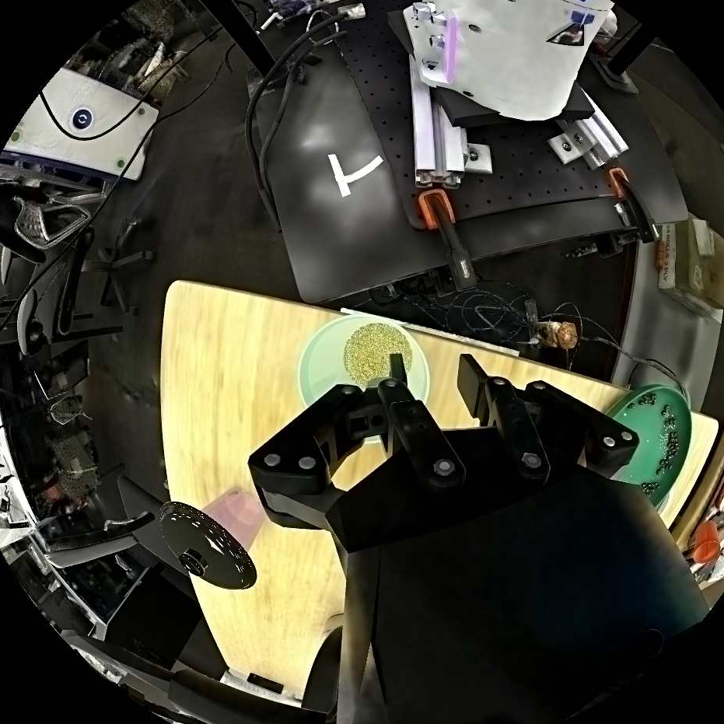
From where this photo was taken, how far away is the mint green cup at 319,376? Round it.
Depth: 19 cm.
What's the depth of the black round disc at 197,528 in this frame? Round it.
Close to 20 cm.
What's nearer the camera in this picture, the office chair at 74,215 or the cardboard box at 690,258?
Closer: the cardboard box
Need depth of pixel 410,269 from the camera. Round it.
Looks like 29 cm.
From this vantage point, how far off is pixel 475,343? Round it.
The camera is 95 cm from pixel 475,343.
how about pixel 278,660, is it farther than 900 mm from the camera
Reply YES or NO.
NO
